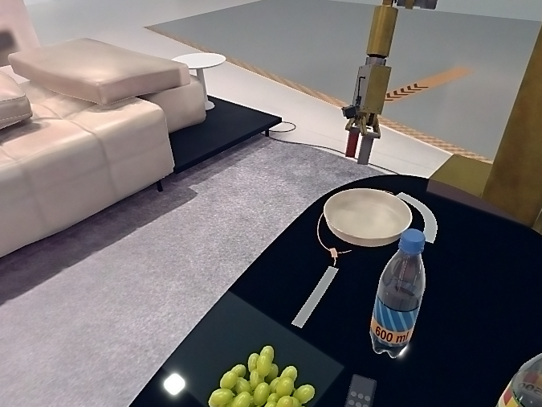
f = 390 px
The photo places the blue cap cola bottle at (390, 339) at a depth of 585 mm.
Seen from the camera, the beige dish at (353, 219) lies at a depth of 913 mm.
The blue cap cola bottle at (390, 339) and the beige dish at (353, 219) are 383 mm apart.
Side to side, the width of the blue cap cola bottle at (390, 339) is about 62 mm.
